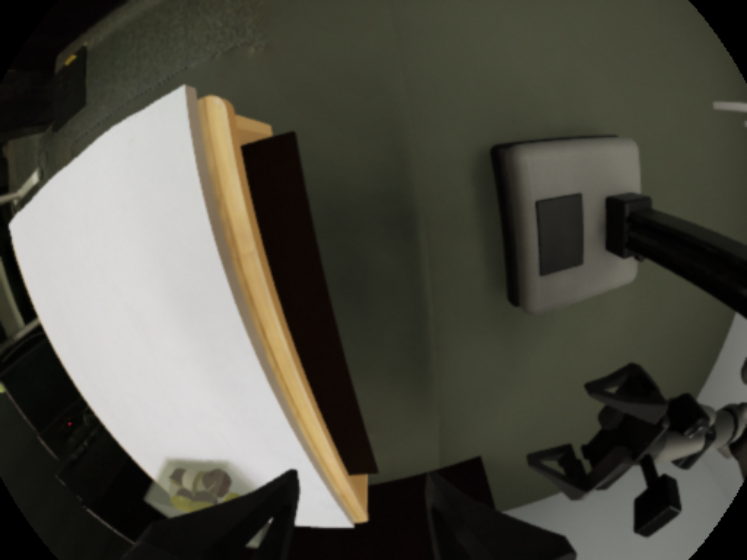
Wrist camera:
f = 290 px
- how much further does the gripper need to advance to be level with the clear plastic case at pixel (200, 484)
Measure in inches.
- 8.2 inches.
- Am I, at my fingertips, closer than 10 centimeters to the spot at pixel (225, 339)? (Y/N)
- N.
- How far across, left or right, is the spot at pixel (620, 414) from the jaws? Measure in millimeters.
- 247 millimeters right.
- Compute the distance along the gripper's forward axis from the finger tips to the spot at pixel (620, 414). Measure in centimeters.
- 8.1 centimeters.
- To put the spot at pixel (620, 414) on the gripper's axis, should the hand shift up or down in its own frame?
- Down.
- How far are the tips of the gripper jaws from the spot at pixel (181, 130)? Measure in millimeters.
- 290 millimeters.
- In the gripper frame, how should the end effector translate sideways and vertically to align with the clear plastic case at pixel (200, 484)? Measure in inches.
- 10.8 inches left, 9.9 inches down.
